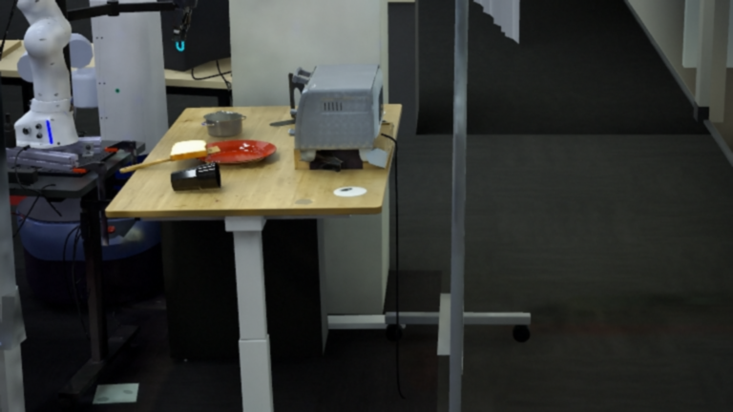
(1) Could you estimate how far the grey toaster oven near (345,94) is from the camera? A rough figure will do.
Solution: Its depth is about 4.3 m.
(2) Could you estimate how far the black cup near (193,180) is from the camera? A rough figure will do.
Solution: Its depth is about 4.2 m.
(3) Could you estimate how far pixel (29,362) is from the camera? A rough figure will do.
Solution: Its depth is about 5.1 m.
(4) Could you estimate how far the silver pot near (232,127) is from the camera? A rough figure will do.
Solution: Its depth is about 4.8 m.
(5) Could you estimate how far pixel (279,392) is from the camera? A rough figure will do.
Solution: Its depth is about 4.8 m.
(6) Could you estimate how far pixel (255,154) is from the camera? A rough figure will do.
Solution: Its depth is about 4.6 m.
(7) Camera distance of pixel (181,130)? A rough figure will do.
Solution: Maybe 4.9 m.
